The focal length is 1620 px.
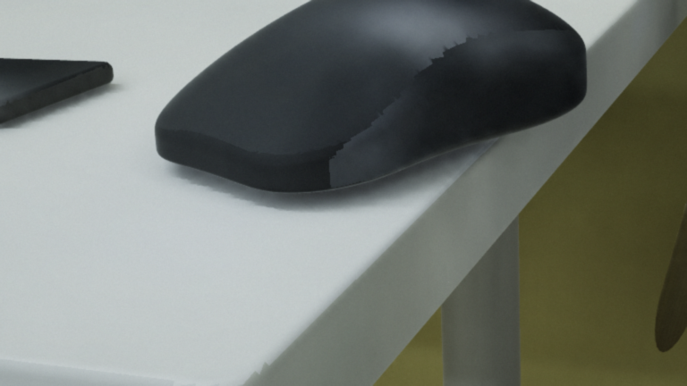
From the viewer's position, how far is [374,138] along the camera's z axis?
337 mm

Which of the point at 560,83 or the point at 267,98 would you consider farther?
the point at 560,83

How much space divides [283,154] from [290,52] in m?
0.031

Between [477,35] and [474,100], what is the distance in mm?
15

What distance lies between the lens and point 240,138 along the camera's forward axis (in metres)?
0.342

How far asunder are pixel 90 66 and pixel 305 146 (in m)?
0.126

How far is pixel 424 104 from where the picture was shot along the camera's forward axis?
345 mm

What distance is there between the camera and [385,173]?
341 mm

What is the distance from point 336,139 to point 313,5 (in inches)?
1.95

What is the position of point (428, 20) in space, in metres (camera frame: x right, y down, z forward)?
(0.019, -0.038, 0.357)

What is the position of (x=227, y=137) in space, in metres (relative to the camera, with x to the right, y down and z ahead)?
(-0.025, -0.012, 0.344)

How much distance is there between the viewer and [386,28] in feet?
1.162

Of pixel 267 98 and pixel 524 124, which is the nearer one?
pixel 267 98

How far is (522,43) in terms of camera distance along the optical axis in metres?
0.365

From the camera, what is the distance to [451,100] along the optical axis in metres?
0.351

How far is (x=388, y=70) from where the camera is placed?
0.345 metres
